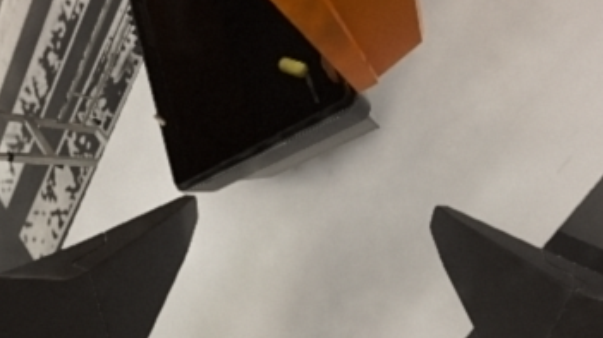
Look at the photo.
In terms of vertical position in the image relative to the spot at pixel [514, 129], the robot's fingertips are further down.
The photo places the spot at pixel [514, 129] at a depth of 282mm.
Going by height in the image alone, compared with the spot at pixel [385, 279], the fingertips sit higher.
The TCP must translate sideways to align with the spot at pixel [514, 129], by 194mm right.
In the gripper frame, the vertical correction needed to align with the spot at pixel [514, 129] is 19mm down.
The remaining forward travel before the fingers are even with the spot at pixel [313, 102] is 277mm.
